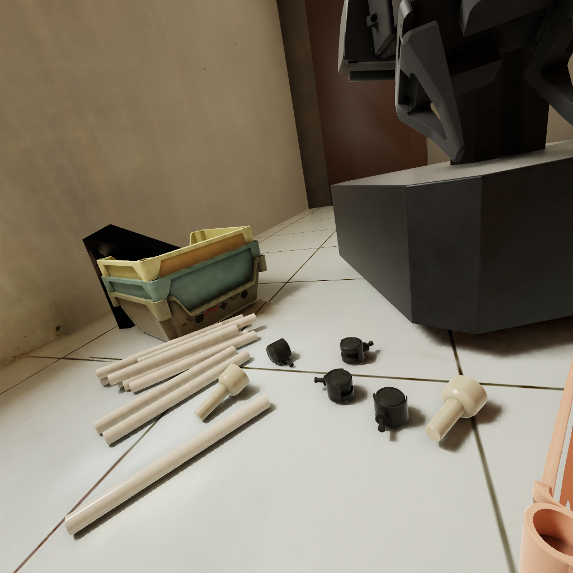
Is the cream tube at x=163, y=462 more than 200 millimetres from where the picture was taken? Yes.
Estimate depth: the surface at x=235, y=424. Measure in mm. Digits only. 384
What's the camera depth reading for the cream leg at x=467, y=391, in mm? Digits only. 330
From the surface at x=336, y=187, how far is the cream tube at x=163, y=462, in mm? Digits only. 702
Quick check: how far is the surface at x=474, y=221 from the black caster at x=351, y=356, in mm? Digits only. 251
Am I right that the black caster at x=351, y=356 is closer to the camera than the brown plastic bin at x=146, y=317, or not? Yes.
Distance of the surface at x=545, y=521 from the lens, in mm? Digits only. 147
